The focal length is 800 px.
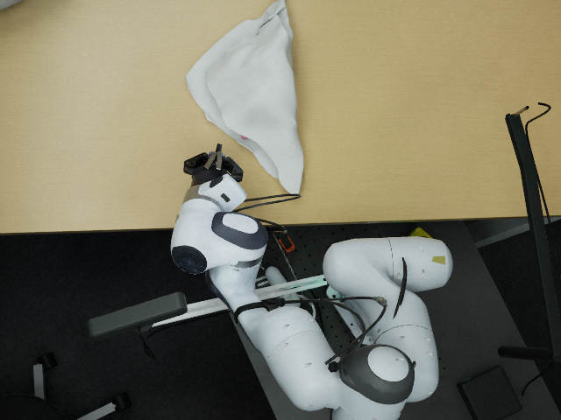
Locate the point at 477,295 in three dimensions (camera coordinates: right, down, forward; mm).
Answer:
(483, 210, 1962)

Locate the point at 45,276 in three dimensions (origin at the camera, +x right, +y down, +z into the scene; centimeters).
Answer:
(-81.5, 22.9, 276.7)

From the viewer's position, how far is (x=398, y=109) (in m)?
1.890

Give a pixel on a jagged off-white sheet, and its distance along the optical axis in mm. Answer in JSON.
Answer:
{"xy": [237, 71], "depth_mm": 1798}

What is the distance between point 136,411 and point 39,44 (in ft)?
4.473

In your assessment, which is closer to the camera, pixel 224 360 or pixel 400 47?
pixel 400 47

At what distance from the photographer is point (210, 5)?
1.906 meters

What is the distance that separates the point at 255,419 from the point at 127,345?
506 mm

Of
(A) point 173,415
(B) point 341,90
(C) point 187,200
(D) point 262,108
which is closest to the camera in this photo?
(C) point 187,200

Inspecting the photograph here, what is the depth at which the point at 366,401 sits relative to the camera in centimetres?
127.3

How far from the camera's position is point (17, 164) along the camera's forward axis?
1.825 metres

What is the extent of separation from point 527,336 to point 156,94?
5.431 feet

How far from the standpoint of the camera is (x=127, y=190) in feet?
6.001

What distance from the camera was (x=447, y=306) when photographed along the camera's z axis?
1.954 m

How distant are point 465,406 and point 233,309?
71.3 cm

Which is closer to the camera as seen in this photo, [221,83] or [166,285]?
[221,83]

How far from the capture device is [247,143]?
6.094 ft

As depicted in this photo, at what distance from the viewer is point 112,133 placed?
1.847 meters
